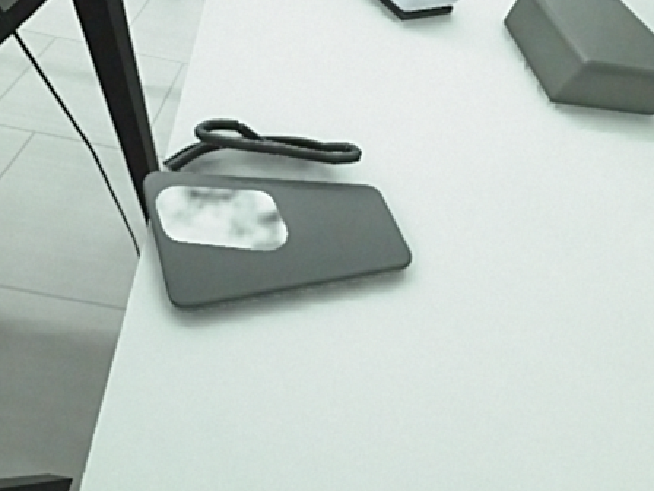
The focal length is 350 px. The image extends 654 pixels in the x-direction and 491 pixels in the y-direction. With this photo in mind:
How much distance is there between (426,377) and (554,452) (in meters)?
0.054

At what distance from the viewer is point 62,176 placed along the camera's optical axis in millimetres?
932

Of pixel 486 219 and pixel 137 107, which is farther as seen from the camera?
pixel 137 107

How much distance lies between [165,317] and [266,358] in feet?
0.149

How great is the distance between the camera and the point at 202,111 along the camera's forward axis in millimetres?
206

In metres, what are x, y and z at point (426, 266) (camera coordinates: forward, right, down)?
(0.189, 0.048, 0.010)

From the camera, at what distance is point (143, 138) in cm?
63.8

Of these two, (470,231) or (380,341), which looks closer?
(380,341)

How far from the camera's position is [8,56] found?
1.107 metres

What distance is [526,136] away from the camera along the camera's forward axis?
26.8cm

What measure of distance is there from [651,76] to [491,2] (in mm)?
171

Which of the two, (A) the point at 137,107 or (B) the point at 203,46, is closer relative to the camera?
(B) the point at 203,46

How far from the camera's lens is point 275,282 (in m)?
0.153

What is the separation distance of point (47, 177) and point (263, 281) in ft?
3.667

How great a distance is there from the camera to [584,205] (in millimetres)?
243

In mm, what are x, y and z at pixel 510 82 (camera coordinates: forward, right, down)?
(302, 142, -130)

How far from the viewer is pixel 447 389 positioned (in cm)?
15.9

